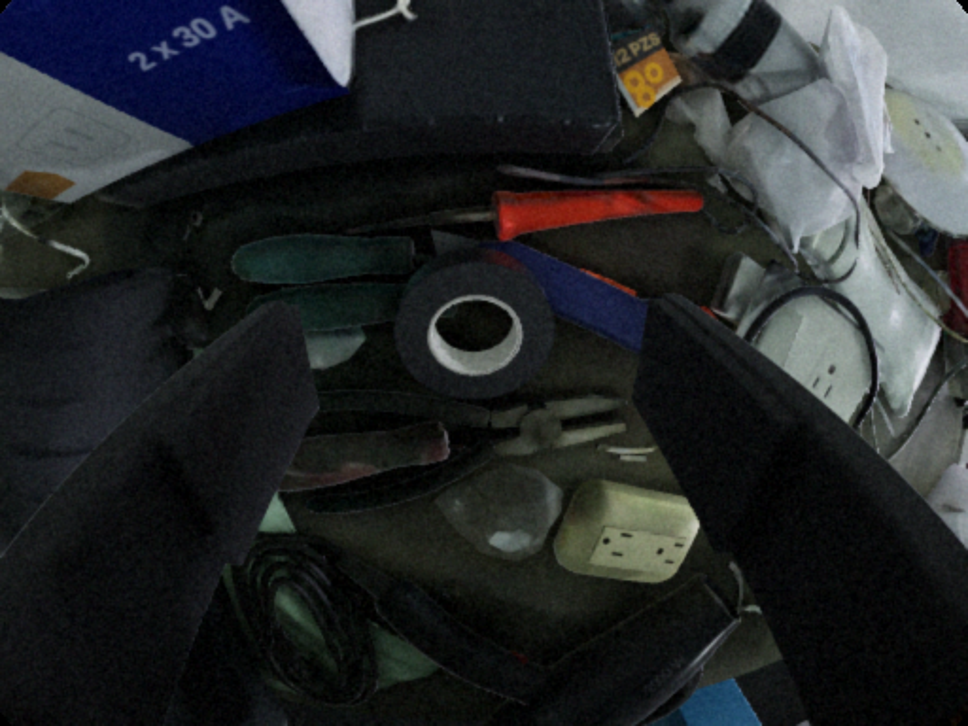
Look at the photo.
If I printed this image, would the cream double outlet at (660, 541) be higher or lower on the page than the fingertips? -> Lower
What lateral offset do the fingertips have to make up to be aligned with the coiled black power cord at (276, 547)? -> Left by 13.6 cm
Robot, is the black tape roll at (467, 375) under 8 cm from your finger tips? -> No
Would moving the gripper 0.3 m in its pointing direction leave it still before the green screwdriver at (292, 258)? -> No
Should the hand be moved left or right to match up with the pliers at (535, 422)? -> Right
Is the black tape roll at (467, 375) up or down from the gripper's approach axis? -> Down
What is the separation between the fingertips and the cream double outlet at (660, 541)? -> 22.1 cm
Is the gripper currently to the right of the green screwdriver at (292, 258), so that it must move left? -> Yes
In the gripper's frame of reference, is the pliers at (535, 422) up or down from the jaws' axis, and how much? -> Down by 10.6 cm
